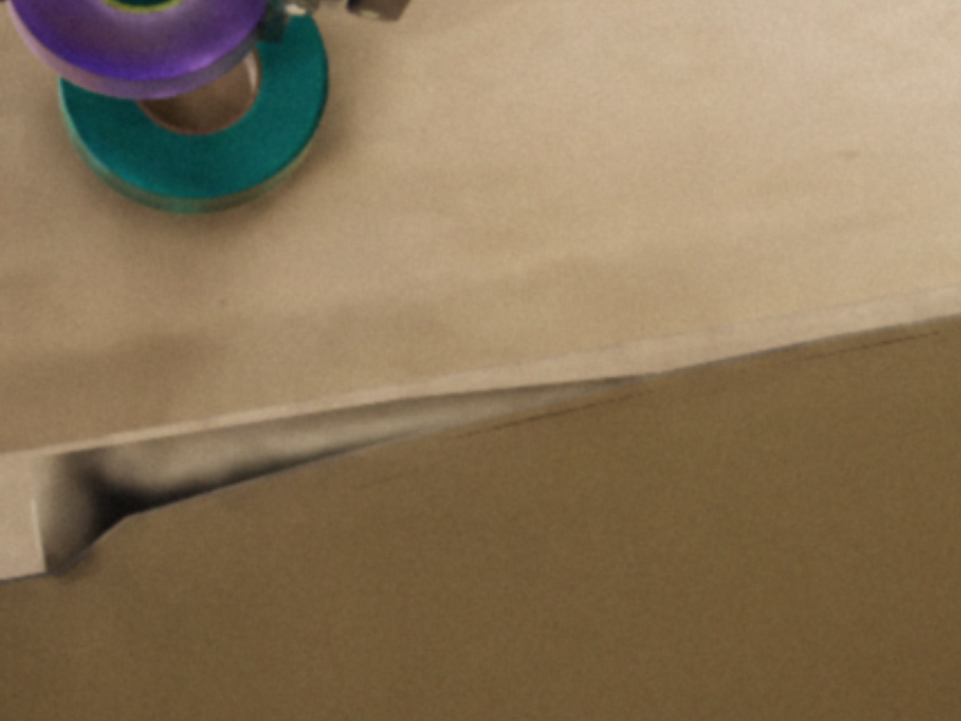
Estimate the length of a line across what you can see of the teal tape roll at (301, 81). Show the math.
Physical size ≈ 6.9 cm
Edge pixels: (83, 159), (327, 95)
Size in pixels = √((327 − 83)² + (159 − 95)²) = 252 px
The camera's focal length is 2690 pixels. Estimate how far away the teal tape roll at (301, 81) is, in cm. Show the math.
Distance = focal length × physical size ÷ size in pixels = 2690 × 6.9 ÷ 252 = 73.7 cm
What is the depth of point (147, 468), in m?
0.271
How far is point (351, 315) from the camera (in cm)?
76.1
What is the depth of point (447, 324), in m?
0.766
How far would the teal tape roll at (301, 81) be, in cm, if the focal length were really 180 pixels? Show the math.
Distance = focal length × physical size ÷ size in pixels = 180 × 6.9 ÷ 252 = 4.9 cm
